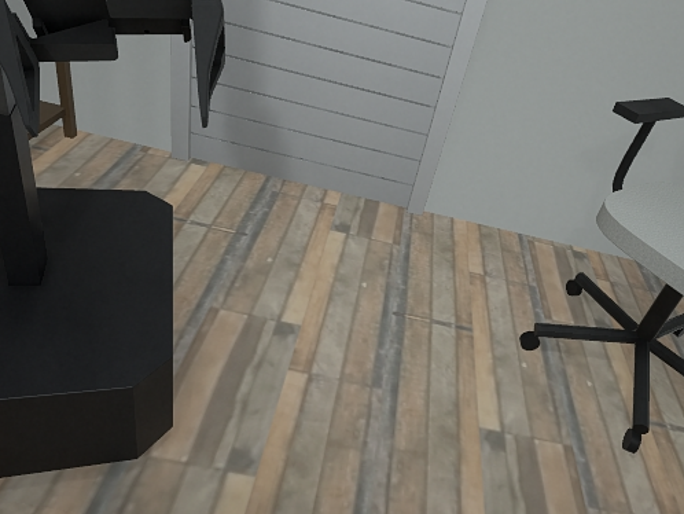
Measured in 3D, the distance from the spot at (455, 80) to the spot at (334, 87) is 0.39 meters.
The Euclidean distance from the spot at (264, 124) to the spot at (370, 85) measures 0.39 meters.
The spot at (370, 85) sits 1.80 meters from the camera.
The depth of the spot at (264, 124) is 1.95 meters.
